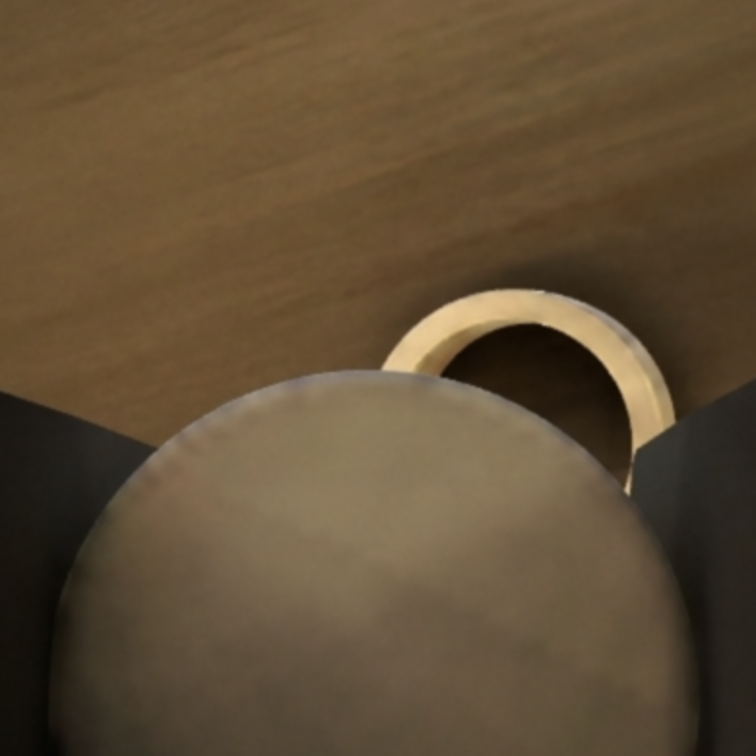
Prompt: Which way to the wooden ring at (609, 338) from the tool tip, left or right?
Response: Right.

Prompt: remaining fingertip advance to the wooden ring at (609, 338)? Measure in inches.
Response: 3.1 inches.

